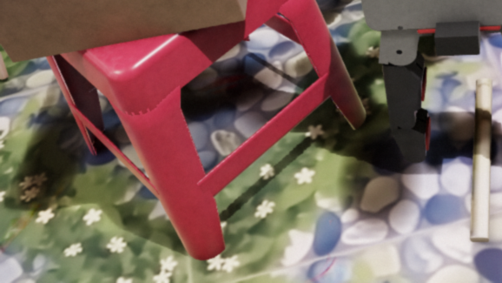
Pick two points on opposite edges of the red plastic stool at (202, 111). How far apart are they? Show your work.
Real span: about 26.8 cm
Edge pixels: (121, 162), (330, 33)
Apparent span = sqrt((330 - 121)^2 + (162 - 33)^2) = 246 px
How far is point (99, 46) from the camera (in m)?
0.76
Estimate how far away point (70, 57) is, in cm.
81.6
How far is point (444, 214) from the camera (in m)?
0.87
